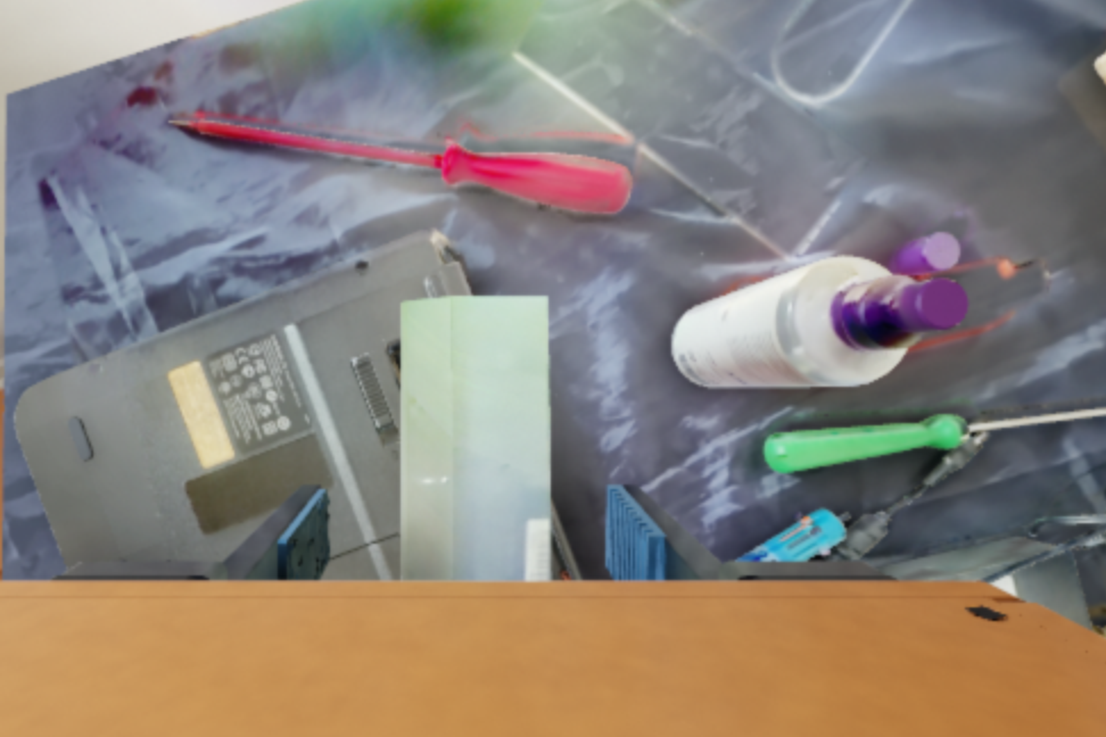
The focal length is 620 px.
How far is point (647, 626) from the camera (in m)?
0.080
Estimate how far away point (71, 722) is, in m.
0.061
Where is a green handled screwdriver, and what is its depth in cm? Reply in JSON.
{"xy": [954, 433], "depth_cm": 33.1}
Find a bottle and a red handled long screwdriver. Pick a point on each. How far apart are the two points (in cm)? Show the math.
Bottle: pixel (788, 330), depth ≈ 22.2 cm
Red handled long screwdriver: pixel (576, 189), depth ≈ 32.7 cm
Gap in the image plane ≈ 10.0 cm
Depth gap = 32.7 − 22.2 = 10.5 cm
Straight-line distance = √(gap in the image plane² + depth gap²) = √(10.0² + 10.5²) = 14.5 cm
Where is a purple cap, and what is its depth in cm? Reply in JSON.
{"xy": [934, 255], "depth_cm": 33.2}
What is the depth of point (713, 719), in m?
0.062
